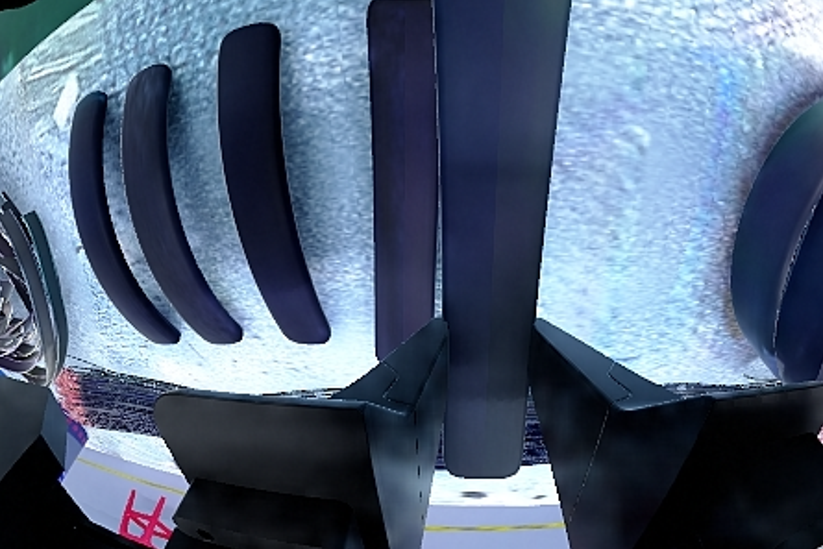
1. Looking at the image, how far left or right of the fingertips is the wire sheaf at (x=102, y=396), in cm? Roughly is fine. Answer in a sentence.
The left-right offset of the wire sheaf at (x=102, y=396) with respect to the end effector is 29 cm left.
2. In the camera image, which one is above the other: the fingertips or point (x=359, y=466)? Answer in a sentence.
The fingertips appear above point (x=359, y=466) in the camera image.
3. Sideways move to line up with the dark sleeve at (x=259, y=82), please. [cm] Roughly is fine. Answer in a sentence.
The left/right gap between the gripper fingers and the dark sleeve at (x=259, y=82) measures 7 cm left.
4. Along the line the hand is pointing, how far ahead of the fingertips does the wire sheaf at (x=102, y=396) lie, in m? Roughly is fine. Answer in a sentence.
Along the tool axis, the wire sheaf at (x=102, y=396) sits beyond the tool tip by 0.07 m.
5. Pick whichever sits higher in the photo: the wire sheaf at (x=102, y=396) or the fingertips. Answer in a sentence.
In the photo, the fingertips appear higher than the wire sheaf at (x=102, y=396).
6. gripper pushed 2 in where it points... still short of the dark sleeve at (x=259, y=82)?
nope
